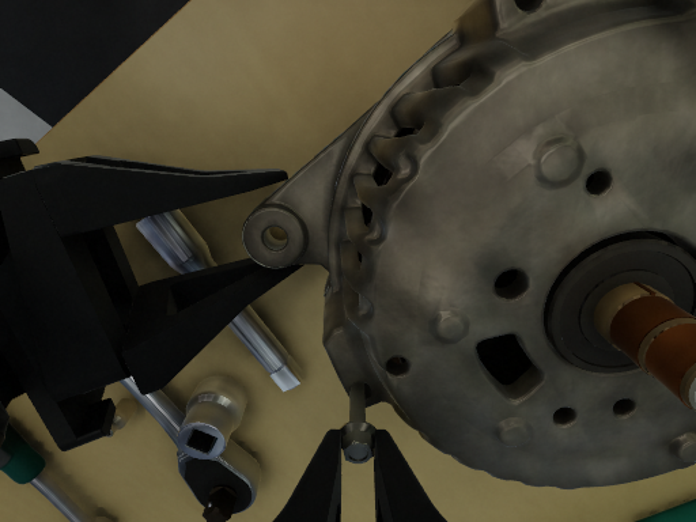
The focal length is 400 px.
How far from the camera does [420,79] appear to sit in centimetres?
10.4

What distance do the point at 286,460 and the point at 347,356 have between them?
0.203 metres

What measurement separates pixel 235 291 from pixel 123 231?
0.106 metres

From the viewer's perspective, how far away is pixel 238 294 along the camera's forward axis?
154 millimetres

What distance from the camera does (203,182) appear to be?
0.139 m

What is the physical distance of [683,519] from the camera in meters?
0.274

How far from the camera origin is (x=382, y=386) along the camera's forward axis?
11.0cm

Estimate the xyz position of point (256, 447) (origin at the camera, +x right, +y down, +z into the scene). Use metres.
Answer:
(-0.062, 0.126, 0.272)

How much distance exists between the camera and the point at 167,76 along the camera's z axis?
0.190 meters

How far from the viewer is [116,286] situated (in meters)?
0.169

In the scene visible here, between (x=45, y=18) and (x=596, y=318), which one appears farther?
(x=45, y=18)

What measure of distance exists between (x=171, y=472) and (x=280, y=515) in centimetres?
26.5

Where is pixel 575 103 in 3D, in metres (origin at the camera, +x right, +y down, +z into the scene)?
(0.042, -0.029, 0.075)

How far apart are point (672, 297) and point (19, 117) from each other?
1.191 m

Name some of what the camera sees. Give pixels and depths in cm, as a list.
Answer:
- through bolt (352, 437): 9.6 cm
- silver socket (201, 426): 21.7 cm

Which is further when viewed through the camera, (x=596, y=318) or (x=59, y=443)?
(x=59, y=443)

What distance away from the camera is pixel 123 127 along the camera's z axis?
198mm

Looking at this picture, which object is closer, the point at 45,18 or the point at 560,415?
the point at 560,415
